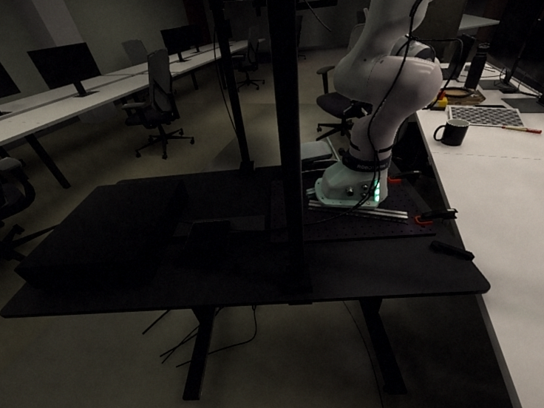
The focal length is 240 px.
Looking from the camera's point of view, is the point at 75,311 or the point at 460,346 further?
the point at 460,346

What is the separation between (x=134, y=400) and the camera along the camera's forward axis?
1.131 meters

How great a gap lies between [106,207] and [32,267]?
22.8cm

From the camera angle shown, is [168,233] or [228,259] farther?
[168,233]

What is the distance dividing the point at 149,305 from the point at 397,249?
0.645 m

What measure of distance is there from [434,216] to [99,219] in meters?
0.981

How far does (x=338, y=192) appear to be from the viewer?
715 mm

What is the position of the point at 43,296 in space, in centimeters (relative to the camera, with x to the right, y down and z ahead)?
(-60.6, 24.0, 66.2)

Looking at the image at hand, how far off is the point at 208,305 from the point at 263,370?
0.763 m

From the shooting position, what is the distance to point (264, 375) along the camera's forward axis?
114.6cm

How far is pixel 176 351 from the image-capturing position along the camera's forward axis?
4.118 feet

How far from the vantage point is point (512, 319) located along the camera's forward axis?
53.0 cm

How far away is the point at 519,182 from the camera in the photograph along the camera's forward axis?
2.732 feet

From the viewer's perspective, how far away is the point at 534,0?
1.152 m

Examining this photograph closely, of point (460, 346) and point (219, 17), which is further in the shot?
point (460, 346)

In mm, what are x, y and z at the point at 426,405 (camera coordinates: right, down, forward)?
(605, 773, 1022)

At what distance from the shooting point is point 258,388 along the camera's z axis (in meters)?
1.115

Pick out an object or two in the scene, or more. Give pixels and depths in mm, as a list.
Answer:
- checkered calibration board [492, 118]: 1173 mm
- black cup [454, 134]: 1008 mm
